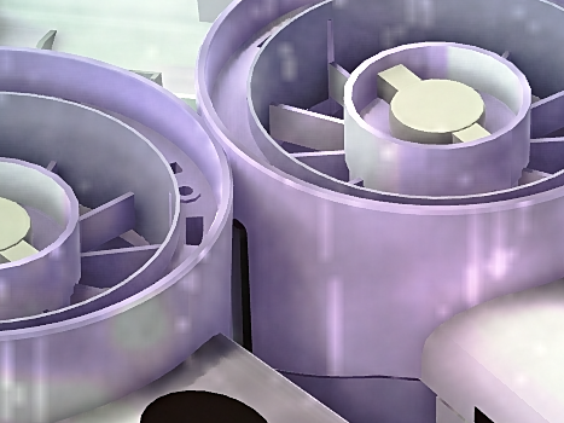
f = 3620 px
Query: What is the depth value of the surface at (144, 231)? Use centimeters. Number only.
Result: 48.2
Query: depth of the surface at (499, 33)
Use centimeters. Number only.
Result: 50.3
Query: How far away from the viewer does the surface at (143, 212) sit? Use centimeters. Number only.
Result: 48.1
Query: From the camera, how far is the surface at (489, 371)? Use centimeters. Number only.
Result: 45.6
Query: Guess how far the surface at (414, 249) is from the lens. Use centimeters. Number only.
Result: 45.6
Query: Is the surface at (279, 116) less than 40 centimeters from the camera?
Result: no
